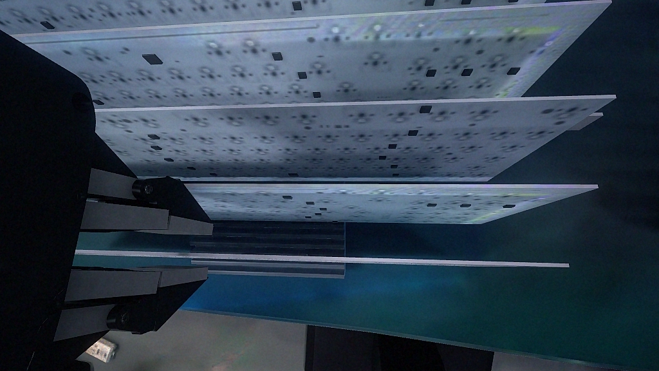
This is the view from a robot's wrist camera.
(1) Find the depth of the white circuit board near <206, 256>.
A: 26.7 cm B: 8.4 cm C: 14.9 cm D: 4.7 cm
Solution: C: 14.9 cm
(2) Distance of pixel <431, 40> relative to the white circuit board near <206, 256>?
A: 2.5 cm B: 4.6 cm C: 8.4 cm D: 15.5 cm
Solution: D: 15.5 cm
(3) Of pixel <457, 258> and pixel <397, 116>, which is a longer way from the camera?
A: pixel <397, 116> B: pixel <457, 258>
Solution: B: pixel <457, 258>
(4) Please compare pixel <431, 40> and pixel <596, 145> and say which is nearer to the camera.
A: pixel <431, 40> B: pixel <596, 145>
Solution: A: pixel <431, 40>
(5) Looking at this photo, would you say pixel <52, 203> is nearer to the camera than pixel <606, 178>?
A: Yes B: No
Solution: A: Yes
(6) Could you work out the distance between pixel <457, 258> and pixel <52, 203>?
A: 28.3 cm B: 44.3 cm
Solution: A: 28.3 cm
(7) Find the depth of pixel <342, 304>.
A: 28.9 cm B: 19.1 cm C: 12.6 cm
Solution: A: 28.9 cm
(8) Could you work out the distance between pixel <606, 178> and pixel <342, 304>?
A: 271.3 cm B: 26.1 cm C: 124.3 cm D: 56.9 cm
Solution: B: 26.1 cm
